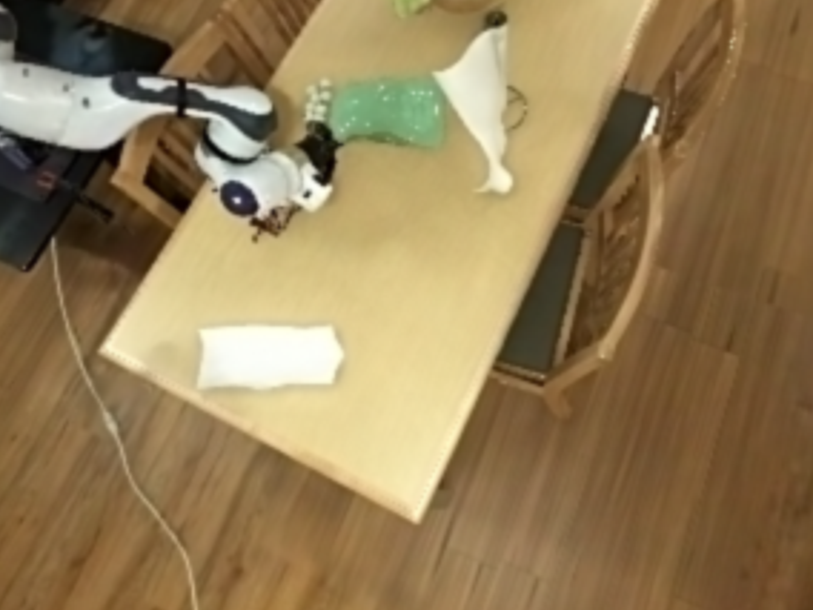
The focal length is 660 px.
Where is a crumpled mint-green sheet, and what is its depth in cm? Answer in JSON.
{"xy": [353, 118], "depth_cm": 136.3}
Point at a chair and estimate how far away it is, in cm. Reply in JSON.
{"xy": [528, 347], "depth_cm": 161.2}
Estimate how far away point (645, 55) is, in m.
2.36
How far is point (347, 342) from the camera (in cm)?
132.5
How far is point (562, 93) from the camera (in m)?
1.47
